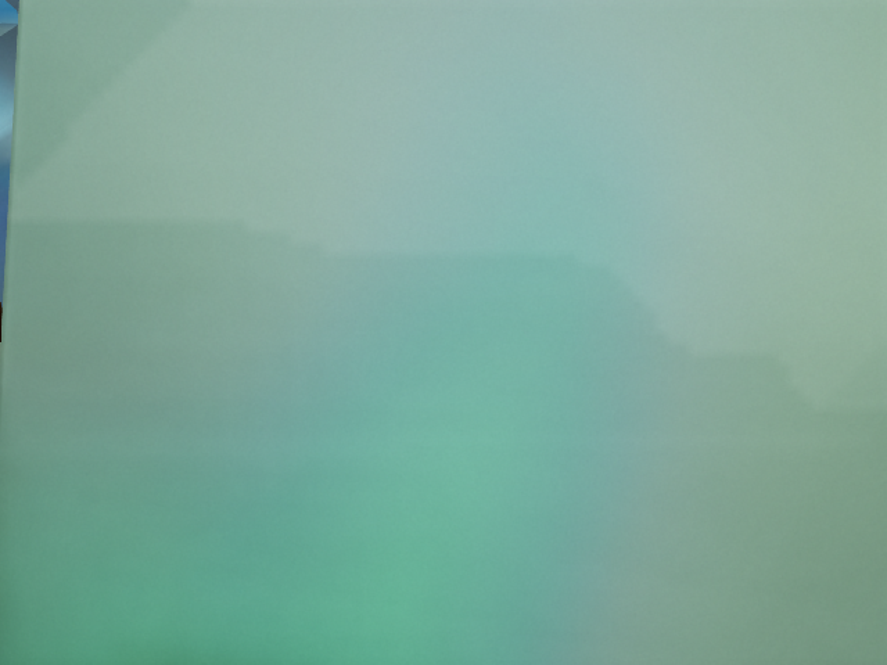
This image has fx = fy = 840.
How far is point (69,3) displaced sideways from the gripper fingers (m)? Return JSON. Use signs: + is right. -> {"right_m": -0.030}
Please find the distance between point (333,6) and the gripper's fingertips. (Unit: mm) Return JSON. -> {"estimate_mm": 28}
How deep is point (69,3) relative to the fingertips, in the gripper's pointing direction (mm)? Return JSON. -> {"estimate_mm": 9}
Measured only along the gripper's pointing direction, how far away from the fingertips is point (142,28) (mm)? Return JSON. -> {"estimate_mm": 7}
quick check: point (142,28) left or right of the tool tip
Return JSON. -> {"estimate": "left"}
